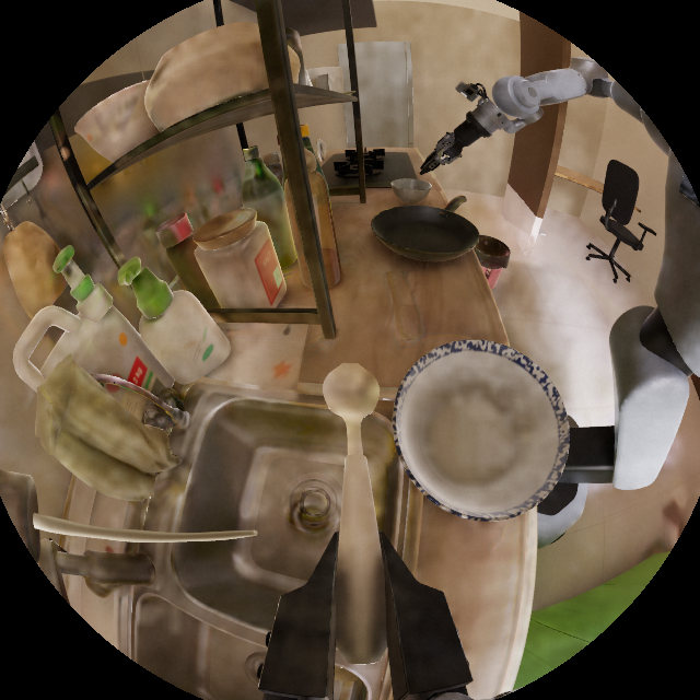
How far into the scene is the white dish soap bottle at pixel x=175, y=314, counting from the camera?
256 mm
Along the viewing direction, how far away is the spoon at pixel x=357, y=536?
63 mm
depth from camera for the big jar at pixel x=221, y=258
294 mm
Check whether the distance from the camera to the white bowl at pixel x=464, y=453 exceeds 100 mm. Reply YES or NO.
YES
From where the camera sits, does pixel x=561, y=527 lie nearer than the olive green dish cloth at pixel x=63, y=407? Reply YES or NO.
NO
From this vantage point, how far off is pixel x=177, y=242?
297 mm
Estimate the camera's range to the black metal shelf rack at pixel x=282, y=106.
130 mm
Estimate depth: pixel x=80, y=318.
182 mm
